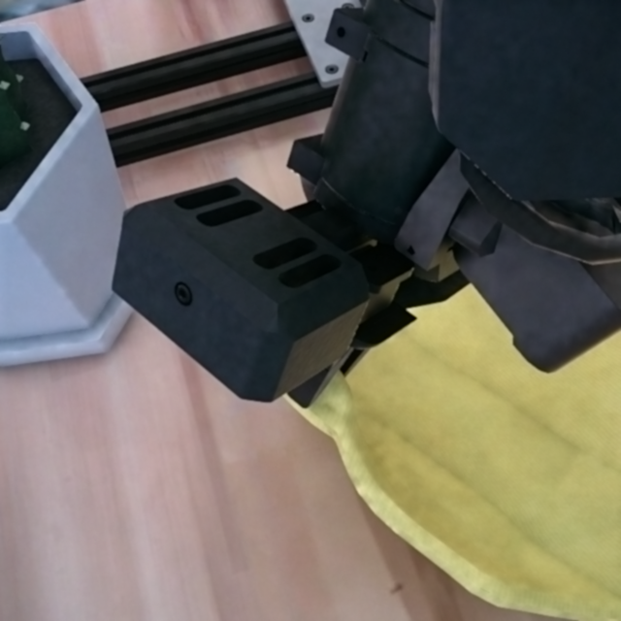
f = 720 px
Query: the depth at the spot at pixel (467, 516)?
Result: 30.3 centimeters
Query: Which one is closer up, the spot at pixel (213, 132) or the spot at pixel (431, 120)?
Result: The spot at pixel (431, 120)
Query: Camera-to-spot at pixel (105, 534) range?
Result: 37.6 centimeters
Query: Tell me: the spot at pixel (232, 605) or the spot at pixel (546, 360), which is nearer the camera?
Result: The spot at pixel (546, 360)
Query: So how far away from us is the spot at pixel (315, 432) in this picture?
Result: 39.5 centimeters
